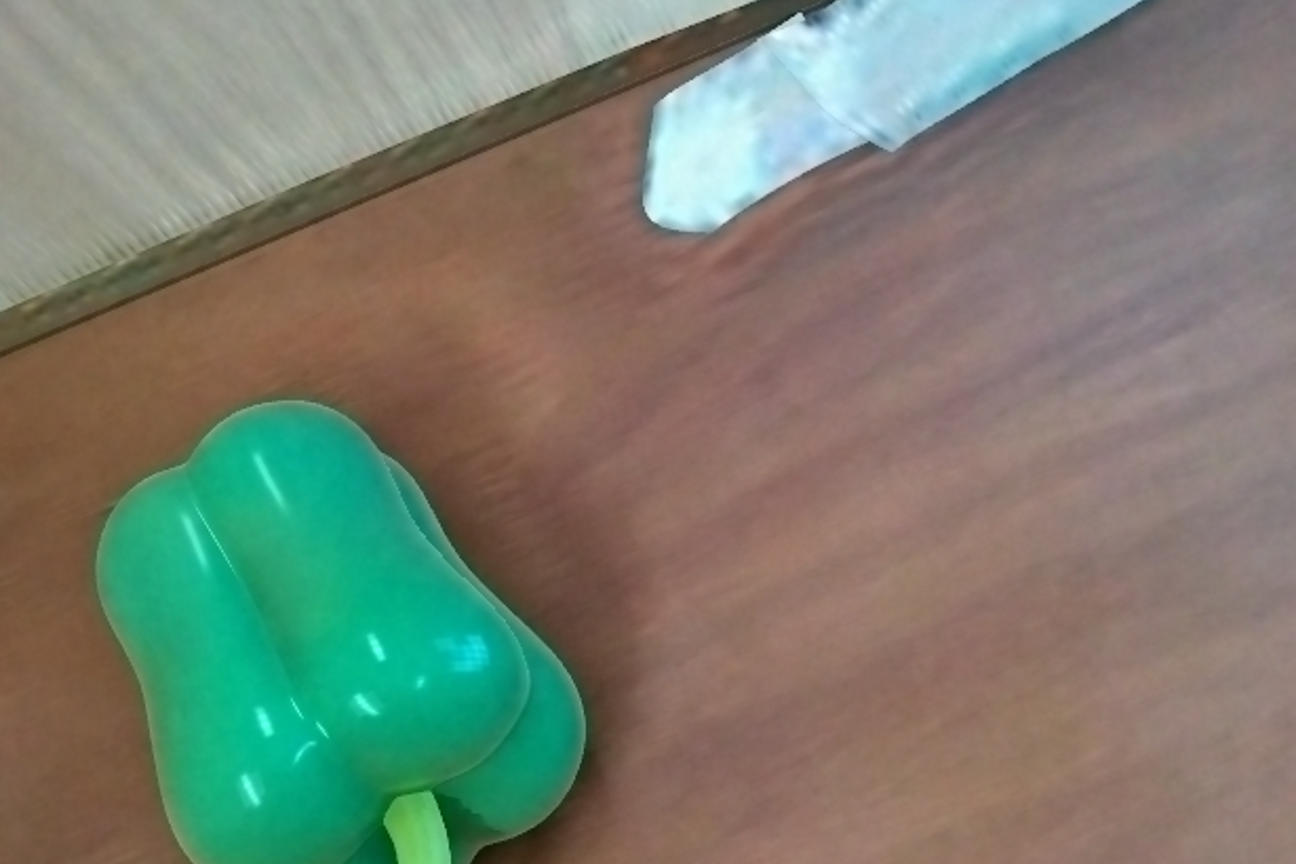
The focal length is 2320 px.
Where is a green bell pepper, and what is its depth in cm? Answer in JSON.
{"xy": [369, 763], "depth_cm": 25.3}
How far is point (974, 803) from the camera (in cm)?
27.2
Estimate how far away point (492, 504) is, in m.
0.305
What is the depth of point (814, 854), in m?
0.274
